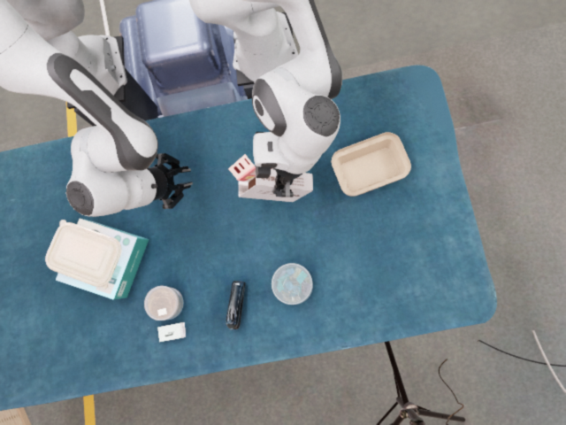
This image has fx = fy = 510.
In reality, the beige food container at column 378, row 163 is 0.2 metres wide.
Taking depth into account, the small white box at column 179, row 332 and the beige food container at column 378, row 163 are 0.7 metres apart.
